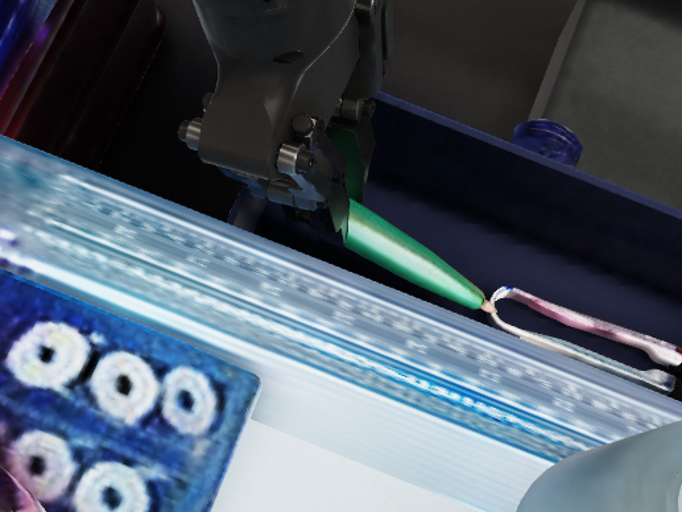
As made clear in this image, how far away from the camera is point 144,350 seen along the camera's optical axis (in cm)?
43.6

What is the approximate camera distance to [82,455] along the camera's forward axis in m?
0.424

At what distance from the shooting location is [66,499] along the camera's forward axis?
42.0 centimetres

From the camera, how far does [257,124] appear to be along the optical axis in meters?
0.418

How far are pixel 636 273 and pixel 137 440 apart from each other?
0.803ft

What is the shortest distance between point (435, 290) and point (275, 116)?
5.93 inches

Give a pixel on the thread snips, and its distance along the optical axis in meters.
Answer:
(674,352), 0.564 meters

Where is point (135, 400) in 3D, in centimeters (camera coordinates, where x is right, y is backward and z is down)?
(-6.3, -43.1, 4.4)

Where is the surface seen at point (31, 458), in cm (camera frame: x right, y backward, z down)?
(-9.3, -42.3, 6.1)

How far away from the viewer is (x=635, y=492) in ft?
1.105

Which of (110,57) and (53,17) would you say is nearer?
(53,17)

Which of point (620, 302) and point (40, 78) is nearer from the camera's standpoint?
point (620, 302)

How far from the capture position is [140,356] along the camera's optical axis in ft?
1.428

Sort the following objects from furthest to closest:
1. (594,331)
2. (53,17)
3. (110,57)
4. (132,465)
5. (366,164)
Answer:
1. (110,57)
2. (53,17)
3. (594,331)
4. (366,164)
5. (132,465)

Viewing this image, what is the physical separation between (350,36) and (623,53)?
1.938ft

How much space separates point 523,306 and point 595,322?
0.101 ft

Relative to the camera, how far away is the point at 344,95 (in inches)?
19.04

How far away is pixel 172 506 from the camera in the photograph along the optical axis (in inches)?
16.61
